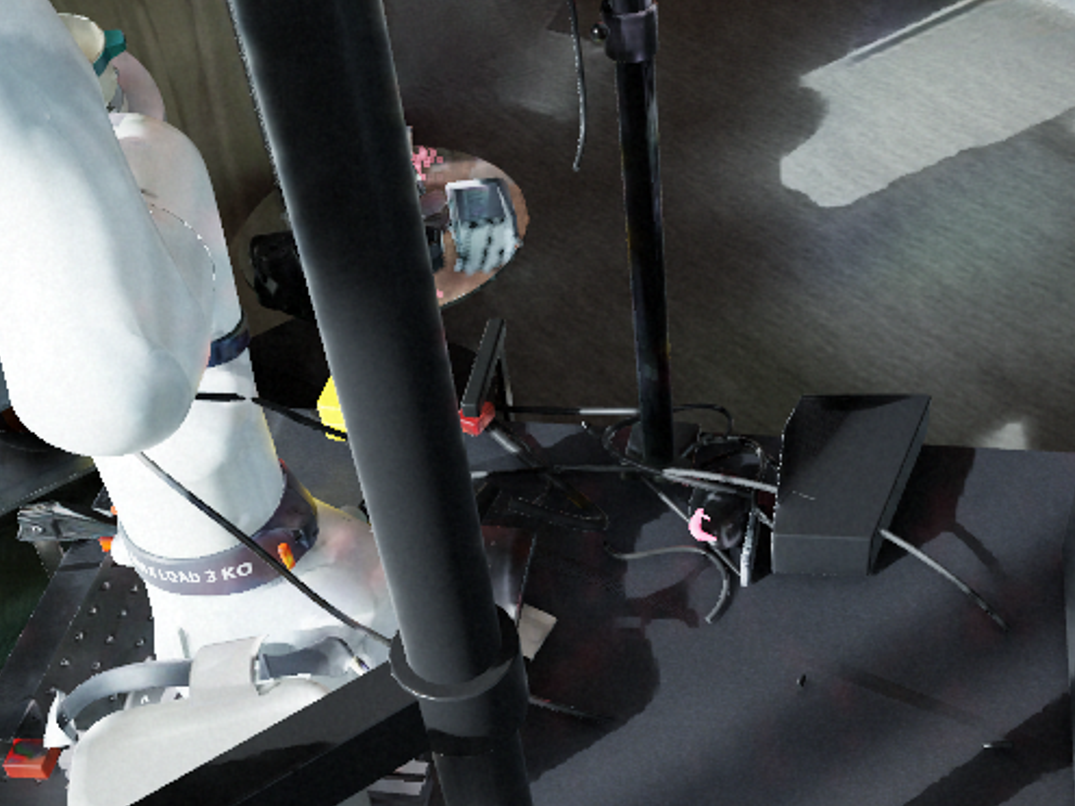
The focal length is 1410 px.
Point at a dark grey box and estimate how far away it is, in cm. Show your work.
Pixel: (839, 533)
Edges: (779, 474), (903, 488)
Apparent span = √((903 − 779)² + (488 − 474)²) = 125 px
True span ≈ 10.1 cm
Depth = focal length × true span / apparent span = 1410 × 10.1 / 125 = 113.9 cm
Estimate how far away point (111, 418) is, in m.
0.740
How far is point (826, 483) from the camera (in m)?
1.122
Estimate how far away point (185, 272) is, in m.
0.784
